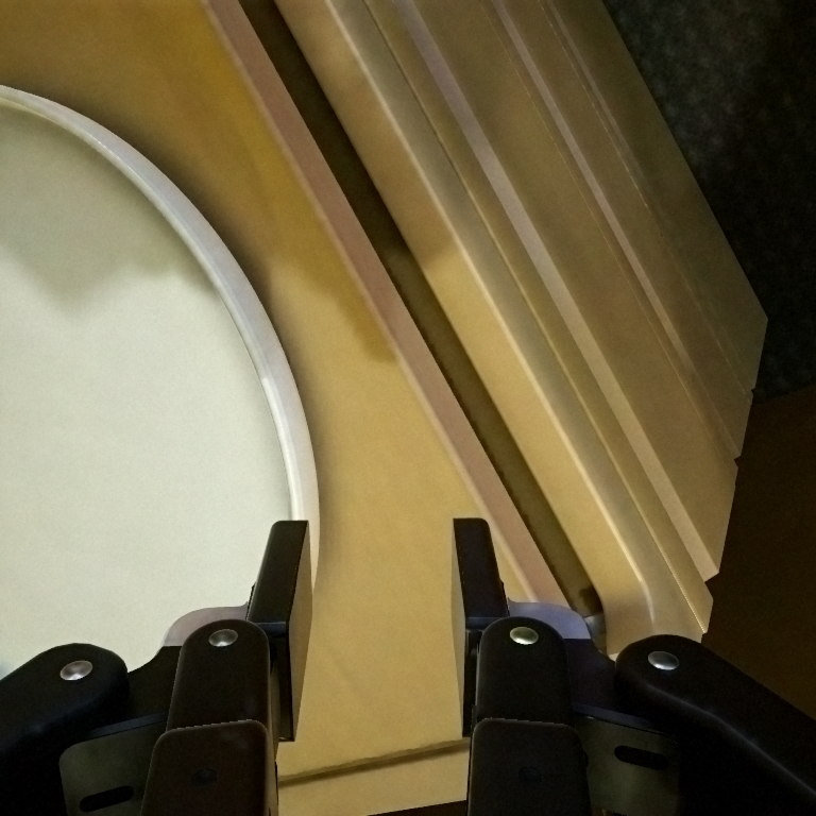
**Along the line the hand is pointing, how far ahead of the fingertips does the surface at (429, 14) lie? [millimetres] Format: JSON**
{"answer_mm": 205}

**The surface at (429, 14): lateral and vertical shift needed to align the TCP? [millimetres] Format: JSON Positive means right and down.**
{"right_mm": 14, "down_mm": -131}

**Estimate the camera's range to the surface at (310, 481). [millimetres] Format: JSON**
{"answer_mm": 240}

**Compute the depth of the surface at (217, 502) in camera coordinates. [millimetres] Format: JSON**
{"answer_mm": 266}

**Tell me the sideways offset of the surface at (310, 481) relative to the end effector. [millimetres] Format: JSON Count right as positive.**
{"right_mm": -25}

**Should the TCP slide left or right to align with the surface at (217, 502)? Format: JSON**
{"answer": "left"}

